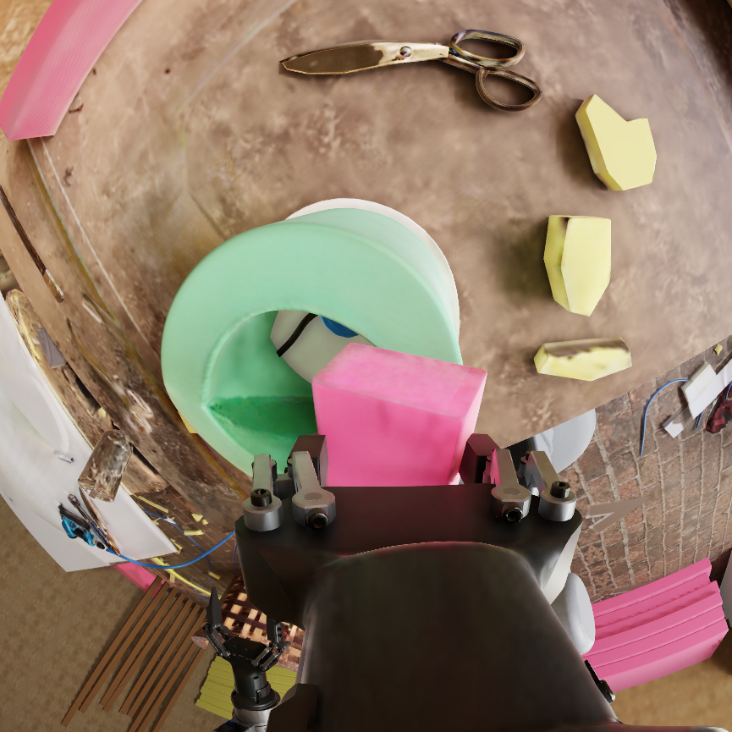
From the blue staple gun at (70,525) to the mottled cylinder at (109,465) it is 0.703 m.
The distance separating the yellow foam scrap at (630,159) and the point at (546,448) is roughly 0.811 m.
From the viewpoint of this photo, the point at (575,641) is 0.350 m away.
